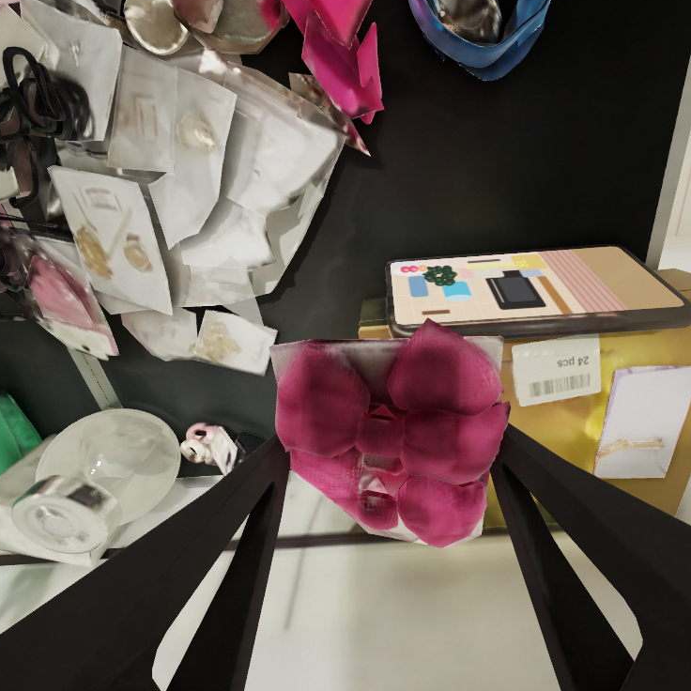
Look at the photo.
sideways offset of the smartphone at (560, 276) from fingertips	Right 11.0 centimeters.
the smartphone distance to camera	18.5 centimeters.
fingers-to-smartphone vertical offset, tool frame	Up 3.1 centimeters.
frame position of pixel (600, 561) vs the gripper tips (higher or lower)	Lower.
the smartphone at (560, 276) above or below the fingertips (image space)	Above.
